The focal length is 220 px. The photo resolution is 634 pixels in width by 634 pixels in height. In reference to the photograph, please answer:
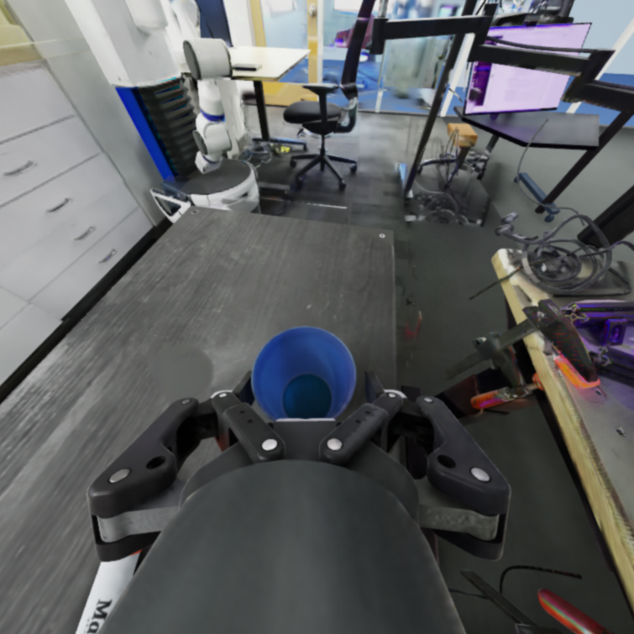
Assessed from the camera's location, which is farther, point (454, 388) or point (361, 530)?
point (454, 388)

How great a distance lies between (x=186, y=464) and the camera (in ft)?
0.632

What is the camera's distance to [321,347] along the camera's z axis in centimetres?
19.1

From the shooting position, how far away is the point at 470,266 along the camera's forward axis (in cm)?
143.4

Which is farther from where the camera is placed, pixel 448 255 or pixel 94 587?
pixel 448 255

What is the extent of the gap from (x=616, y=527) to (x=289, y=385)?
0.320m

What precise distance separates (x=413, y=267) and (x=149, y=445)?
1566mm

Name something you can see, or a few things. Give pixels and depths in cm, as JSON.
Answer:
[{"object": "blue cup", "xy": [311, 380], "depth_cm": 23.1}]

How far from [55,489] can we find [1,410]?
11.0 cm

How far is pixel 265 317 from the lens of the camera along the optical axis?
0.914ft

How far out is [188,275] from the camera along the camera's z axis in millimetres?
317

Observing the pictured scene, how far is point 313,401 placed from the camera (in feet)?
0.719

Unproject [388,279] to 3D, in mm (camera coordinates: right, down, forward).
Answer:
(107, -58, 318)

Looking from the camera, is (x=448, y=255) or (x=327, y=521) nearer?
(x=327, y=521)

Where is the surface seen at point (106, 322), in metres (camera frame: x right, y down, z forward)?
(-0.261, 0.004, 0.272)

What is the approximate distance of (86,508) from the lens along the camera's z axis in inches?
6.95

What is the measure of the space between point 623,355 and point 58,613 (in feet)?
1.793

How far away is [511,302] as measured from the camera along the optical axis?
341mm
